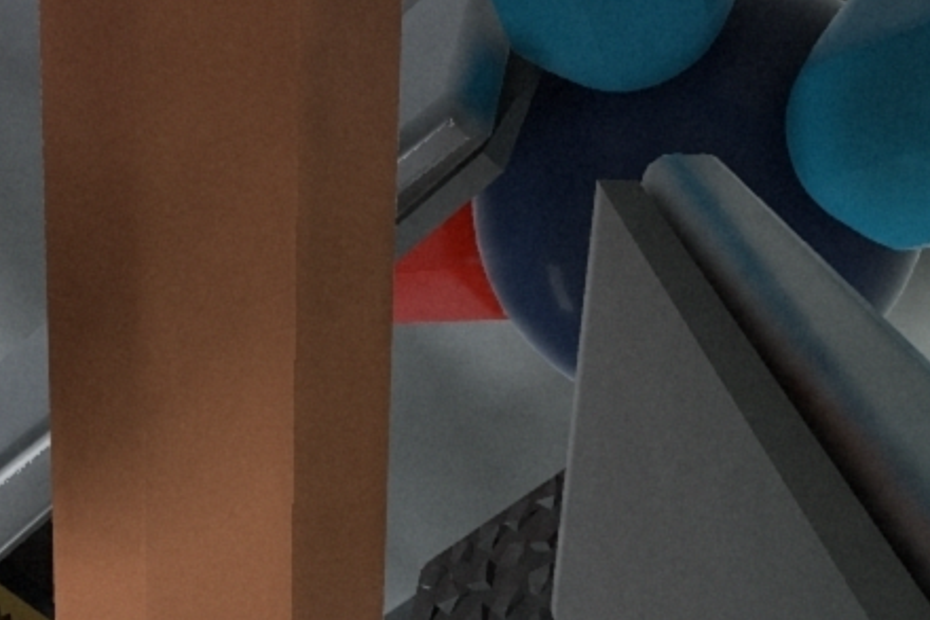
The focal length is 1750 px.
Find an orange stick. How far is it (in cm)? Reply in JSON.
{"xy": [216, 265], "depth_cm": 8.1}
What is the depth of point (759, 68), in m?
0.118
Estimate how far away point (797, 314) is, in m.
0.066
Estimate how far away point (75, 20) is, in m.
0.080
